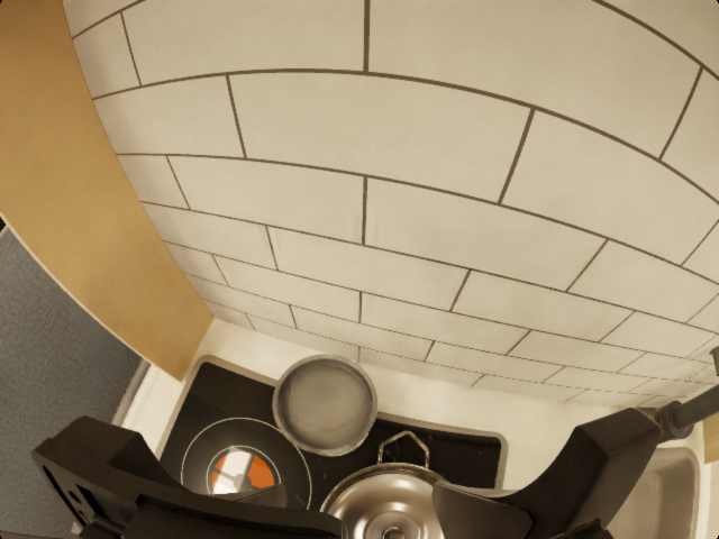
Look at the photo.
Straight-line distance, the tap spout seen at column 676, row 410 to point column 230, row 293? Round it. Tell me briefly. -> 40 centimeters or so.
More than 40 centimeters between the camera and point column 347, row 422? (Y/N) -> N
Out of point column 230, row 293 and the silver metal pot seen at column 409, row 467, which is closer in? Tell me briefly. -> Closer: the silver metal pot seen at column 409, row 467
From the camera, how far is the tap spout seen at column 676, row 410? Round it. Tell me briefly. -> The depth is 15 centimeters.
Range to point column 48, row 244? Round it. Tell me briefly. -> Approximately 10 centimeters.
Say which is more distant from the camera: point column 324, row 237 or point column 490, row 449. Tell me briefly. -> Point column 490, row 449 lies farther out.
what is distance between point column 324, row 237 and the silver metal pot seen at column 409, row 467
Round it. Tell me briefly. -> Somewhere around 16 centimeters.
